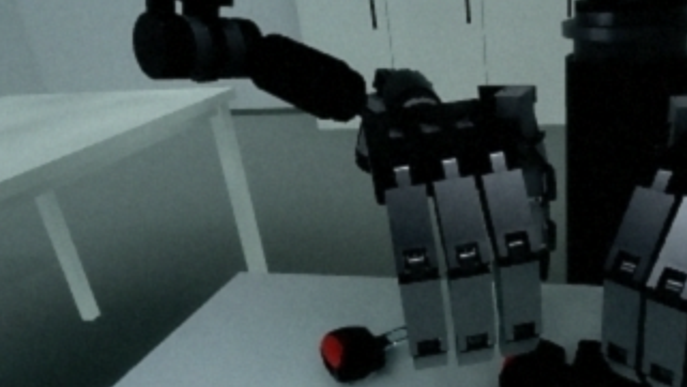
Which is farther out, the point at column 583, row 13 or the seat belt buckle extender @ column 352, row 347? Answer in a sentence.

Between the point at column 583, row 13 and the seat belt buckle extender @ column 352, row 347, the greater distance from the camera belongs to the point at column 583, row 13.

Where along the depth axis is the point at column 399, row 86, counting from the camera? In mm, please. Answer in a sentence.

The estimated depth of the point at column 399, row 86 from the camera is 607 millimeters.

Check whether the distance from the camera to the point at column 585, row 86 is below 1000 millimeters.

yes

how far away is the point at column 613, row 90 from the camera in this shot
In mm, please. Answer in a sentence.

The distance from the camera to the point at column 613, row 90 comes out to 719 millimeters.

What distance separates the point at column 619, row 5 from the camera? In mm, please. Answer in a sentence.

The z-distance from the camera to the point at column 619, row 5 is 697 millimeters.

